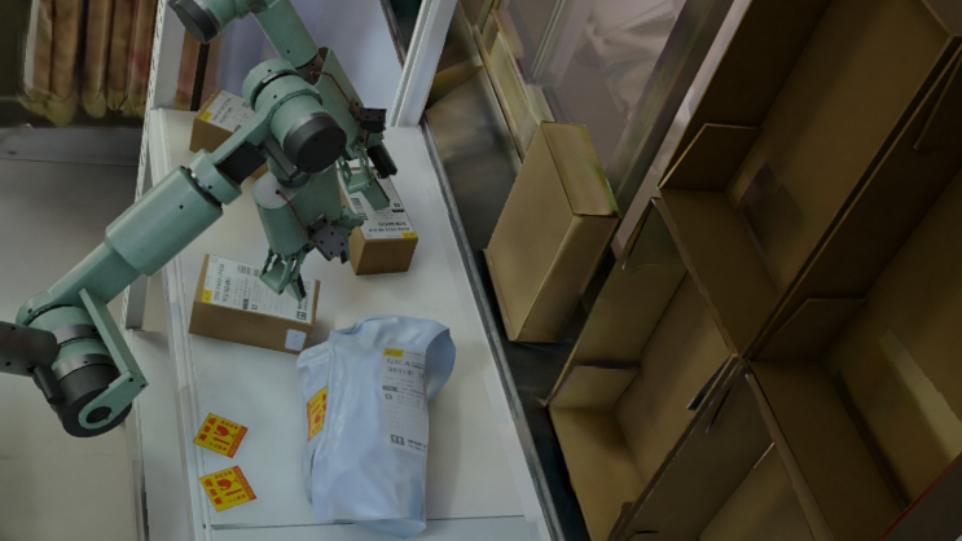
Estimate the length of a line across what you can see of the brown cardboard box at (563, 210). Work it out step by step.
Physical size ≈ 26.3 cm
Edge pixels: (512, 332), (592, 142)
Size in pixels = √((592 - 512)² + (332 - 142)²) = 206 px
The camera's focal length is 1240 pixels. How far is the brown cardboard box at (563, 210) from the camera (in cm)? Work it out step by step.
Distance = focal length · physical size / size in pixels = 1240 · 26.3 / 206 = 158.3 cm
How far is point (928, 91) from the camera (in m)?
0.922
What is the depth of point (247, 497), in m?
1.369
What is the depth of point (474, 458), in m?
1.499
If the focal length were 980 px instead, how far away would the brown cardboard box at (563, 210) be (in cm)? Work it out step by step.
Distance = focal length · physical size / size in pixels = 980 · 26.3 / 206 = 125.1 cm
